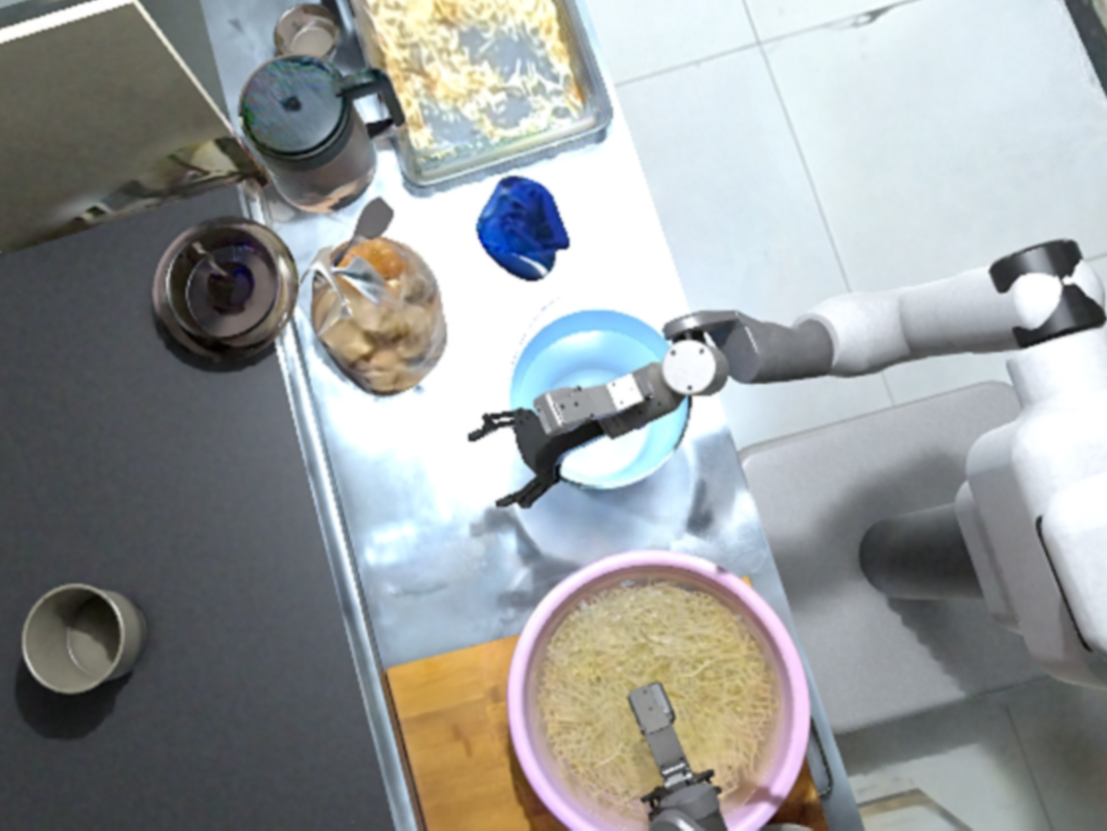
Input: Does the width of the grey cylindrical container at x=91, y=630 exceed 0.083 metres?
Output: Yes.
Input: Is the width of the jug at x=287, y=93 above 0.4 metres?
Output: No.
